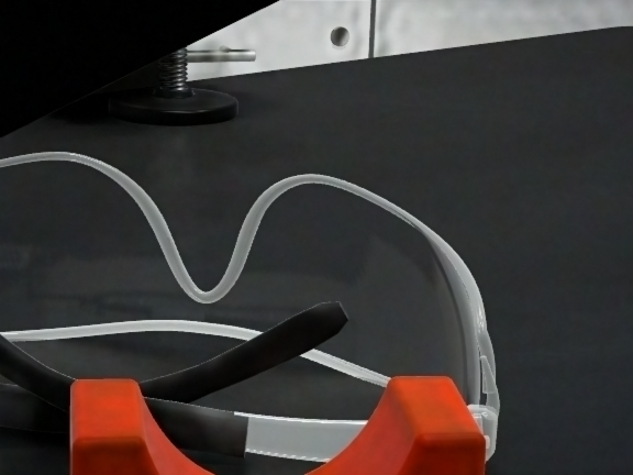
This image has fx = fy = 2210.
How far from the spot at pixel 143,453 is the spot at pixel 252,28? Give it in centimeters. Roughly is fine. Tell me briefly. Roughly 166 centimeters in a straight line.
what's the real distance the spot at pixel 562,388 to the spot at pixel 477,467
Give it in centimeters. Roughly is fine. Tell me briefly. Close to 12 centimeters.
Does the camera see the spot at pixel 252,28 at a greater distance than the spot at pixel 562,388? Yep.
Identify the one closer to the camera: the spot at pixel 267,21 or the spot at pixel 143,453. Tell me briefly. The spot at pixel 143,453, I think.
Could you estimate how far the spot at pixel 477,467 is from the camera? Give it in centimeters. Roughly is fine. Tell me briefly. 33 centimeters or so.
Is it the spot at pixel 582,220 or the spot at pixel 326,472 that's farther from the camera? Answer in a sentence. That would be the spot at pixel 582,220.
